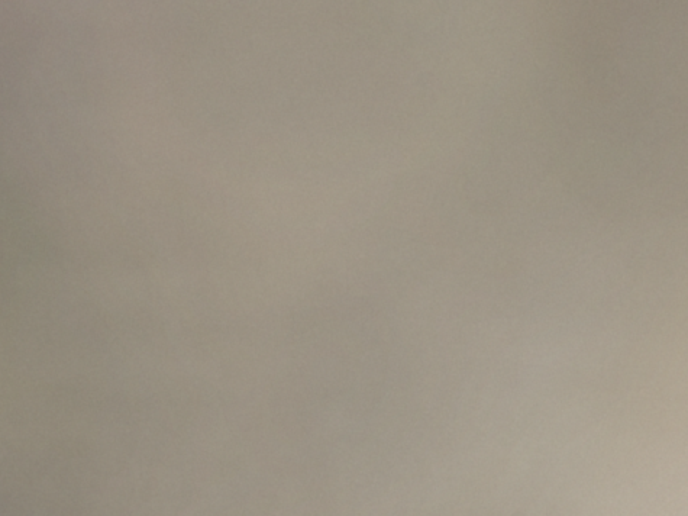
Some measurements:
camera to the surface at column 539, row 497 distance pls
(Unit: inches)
About 12.3in.

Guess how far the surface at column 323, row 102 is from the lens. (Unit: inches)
About 10.8in.

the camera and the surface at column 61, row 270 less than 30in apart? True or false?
True.

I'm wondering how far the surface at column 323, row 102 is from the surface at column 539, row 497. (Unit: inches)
About 5.5in.

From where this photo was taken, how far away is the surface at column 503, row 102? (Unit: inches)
About 10.9in.

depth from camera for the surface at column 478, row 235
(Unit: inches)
About 11.3in.

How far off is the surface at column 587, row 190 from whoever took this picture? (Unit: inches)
About 11.3in.

